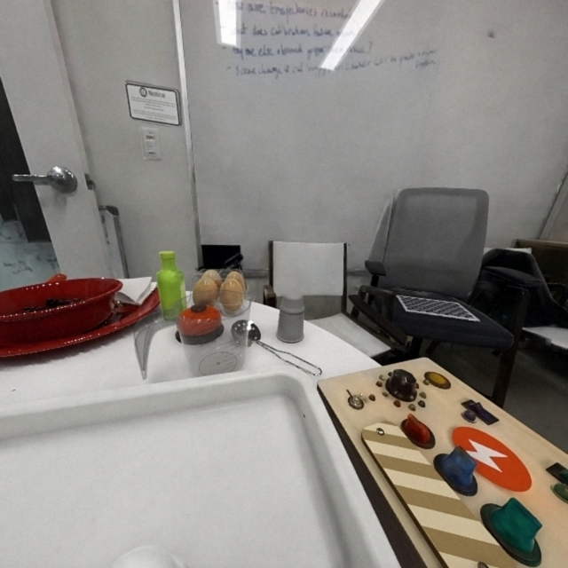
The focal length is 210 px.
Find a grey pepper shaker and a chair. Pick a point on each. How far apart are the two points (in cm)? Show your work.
Grey pepper shaker: at (293, 324), depth: about 30.4 cm
Chair: at (310, 275), depth: about 118.2 cm
Difference in the image plane: about 17.3 cm
Depth difference = 118.2 - 30.4 = 87.8 cm
Straight-line distance = sqrt(difference in the image plane^2 + depth difference^2) = sqrt(17.3^2 + 87.8^2) = 89.5 cm
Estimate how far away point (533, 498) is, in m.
0.126
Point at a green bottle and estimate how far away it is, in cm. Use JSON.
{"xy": [169, 291], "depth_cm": 33.5}
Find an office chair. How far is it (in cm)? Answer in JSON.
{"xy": [434, 219], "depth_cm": 117.6}
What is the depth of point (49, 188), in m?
0.790
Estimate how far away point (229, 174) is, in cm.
101.5
